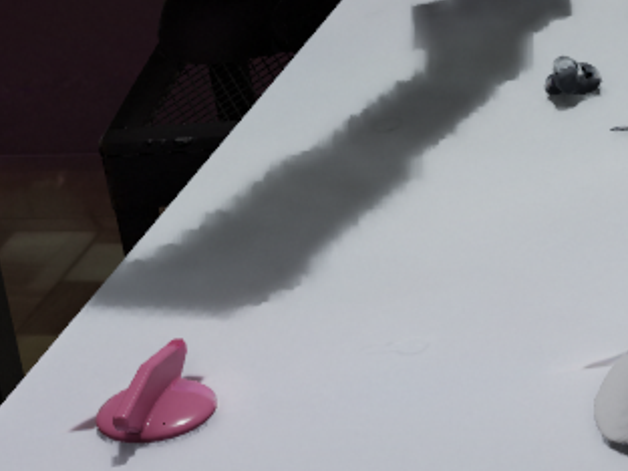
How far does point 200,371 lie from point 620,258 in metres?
0.277

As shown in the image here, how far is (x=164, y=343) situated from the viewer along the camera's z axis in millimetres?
3128

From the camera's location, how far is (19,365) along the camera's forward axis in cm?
381.7

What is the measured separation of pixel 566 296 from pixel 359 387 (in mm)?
154

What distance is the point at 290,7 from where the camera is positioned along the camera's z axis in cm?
425.4

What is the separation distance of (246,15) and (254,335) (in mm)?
1192

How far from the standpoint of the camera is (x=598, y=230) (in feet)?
10.391

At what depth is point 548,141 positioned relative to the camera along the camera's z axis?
10.838 feet

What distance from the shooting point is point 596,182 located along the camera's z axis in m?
3.233

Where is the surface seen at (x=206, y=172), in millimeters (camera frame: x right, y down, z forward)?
(-73, -43, 3355)

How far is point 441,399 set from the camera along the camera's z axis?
2993mm

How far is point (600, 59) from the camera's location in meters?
3.412

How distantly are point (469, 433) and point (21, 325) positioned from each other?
7.988 feet

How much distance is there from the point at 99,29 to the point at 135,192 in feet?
4.314

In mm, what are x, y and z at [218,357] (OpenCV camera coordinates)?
(-60, 76, 3097)

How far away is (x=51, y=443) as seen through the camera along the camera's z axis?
302.9 cm

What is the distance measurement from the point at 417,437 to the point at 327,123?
485mm

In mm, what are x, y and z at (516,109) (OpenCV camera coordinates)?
(137, -85, 3360)
